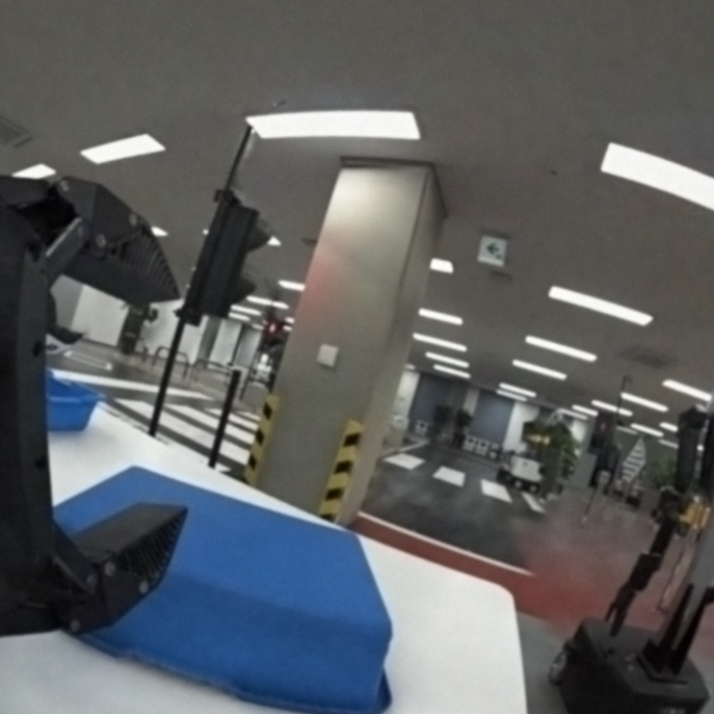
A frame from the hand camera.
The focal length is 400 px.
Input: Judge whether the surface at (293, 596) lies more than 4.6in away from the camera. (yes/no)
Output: yes
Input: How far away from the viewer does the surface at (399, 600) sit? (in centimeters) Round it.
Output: The camera is 43cm from the surface at (399, 600).
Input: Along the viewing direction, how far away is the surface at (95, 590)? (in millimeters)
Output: Somewhere near 86mm.
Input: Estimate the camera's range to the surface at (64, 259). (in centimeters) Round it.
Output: Its depth is about 9cm.
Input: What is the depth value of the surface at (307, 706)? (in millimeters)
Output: Roughly 200mm.
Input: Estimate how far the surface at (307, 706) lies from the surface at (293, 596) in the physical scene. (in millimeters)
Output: Straight line: 85mm.
